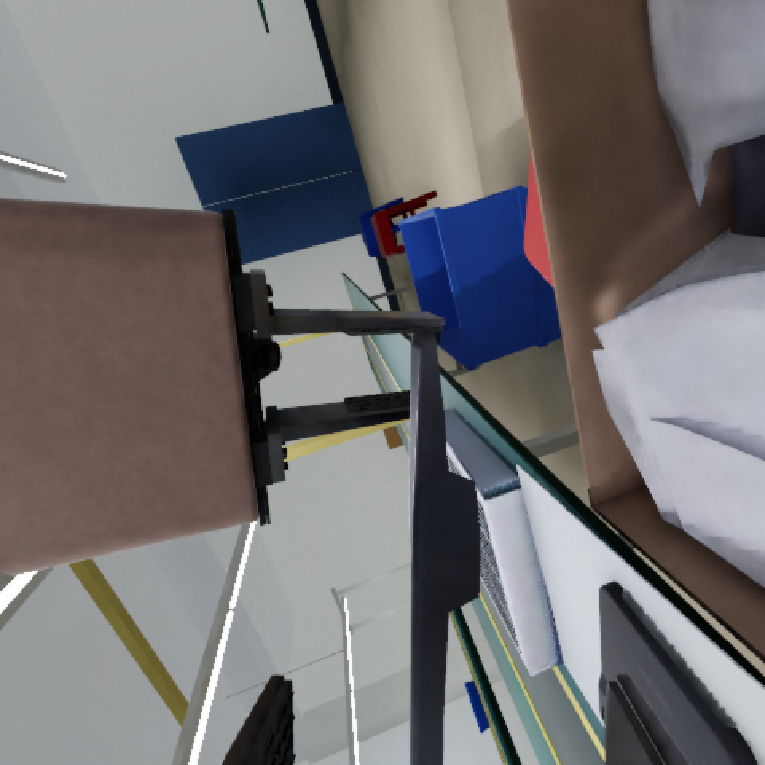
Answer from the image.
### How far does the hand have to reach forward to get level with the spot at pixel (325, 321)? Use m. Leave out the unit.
0.092

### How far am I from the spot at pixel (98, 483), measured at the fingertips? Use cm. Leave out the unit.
15.8

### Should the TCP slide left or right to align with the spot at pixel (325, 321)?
left

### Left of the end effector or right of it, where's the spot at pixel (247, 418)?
left

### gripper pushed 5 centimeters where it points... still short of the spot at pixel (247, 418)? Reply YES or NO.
YES.

